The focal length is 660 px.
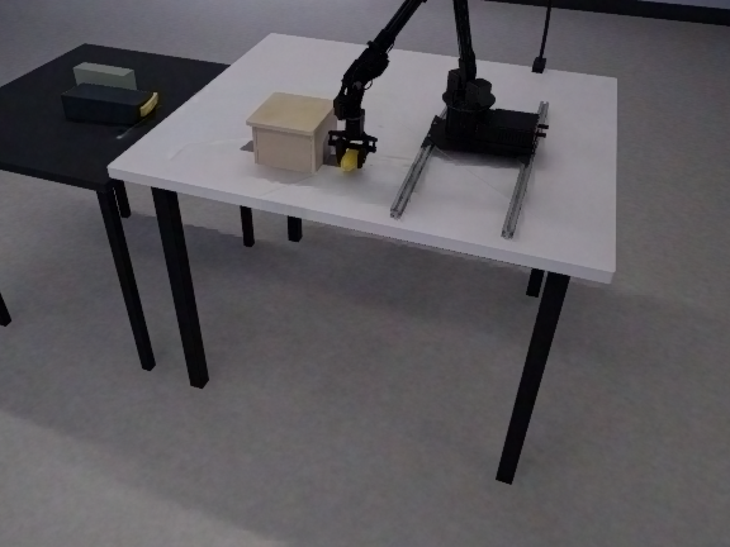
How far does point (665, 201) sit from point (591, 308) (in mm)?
800

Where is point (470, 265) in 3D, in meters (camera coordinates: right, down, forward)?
(0.367, -0.029, 2.338)

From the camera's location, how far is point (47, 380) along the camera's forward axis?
185.9 centimetres

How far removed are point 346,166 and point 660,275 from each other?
4.789 feet

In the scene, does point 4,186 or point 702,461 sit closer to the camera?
point 702,461

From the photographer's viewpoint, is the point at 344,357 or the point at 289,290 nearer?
the point at 344,357

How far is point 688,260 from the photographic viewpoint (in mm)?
2395

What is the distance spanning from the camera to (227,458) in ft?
5.497

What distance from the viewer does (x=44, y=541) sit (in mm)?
1483

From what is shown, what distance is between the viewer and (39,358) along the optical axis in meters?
1.923

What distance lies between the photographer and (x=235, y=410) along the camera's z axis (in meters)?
1.798

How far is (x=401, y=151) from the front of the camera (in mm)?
1471

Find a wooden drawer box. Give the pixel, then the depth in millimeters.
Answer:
(283, 143), 1362 millimeters

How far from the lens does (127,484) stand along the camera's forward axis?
1607 mm

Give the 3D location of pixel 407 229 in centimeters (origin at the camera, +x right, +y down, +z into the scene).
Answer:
(7.8, -8.1, 123.4)

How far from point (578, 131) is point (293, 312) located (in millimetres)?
1017

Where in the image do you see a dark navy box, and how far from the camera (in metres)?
(89,99), 1.675 metres

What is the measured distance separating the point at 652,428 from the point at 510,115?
944 mm

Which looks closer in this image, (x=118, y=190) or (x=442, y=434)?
(x=442, y=434)
